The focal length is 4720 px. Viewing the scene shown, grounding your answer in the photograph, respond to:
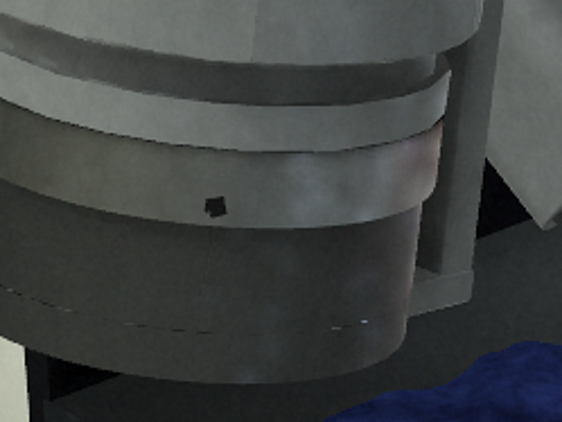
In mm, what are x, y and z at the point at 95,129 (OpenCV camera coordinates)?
(-32, -14, 821)

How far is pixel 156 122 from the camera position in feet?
2.681

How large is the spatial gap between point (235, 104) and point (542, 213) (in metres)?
0.364

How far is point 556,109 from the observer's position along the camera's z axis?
1.157m

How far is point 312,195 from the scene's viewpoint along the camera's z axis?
0.825 meters

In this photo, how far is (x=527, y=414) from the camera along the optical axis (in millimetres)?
1390

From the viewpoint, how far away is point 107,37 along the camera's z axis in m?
0.811

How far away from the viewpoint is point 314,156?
0.823 m

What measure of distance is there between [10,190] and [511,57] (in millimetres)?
342

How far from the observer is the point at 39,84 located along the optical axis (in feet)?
2.710

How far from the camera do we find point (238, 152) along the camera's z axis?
818 mm

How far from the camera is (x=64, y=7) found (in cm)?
81.4

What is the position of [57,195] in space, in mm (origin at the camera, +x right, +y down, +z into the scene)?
(-39, -3, 828)

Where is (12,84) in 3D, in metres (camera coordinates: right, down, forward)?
(-0.047, -0.022, 0.831)
